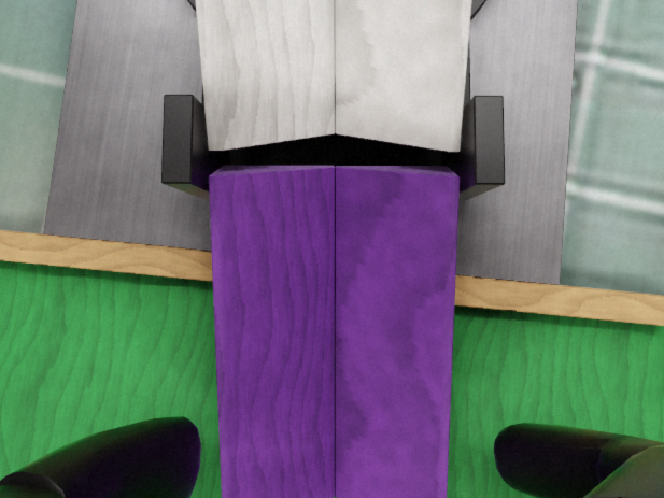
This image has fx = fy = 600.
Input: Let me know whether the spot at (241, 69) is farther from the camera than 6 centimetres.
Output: yep
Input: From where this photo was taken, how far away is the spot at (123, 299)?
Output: approximately 17.1 centimetres
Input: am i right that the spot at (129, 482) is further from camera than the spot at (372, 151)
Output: nope
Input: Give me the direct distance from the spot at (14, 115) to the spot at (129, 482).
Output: approximately 11.6 centimetres
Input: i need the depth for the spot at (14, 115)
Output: approximately 17.5 centimetres
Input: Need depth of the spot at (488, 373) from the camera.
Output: approximately 16.9 centimetres
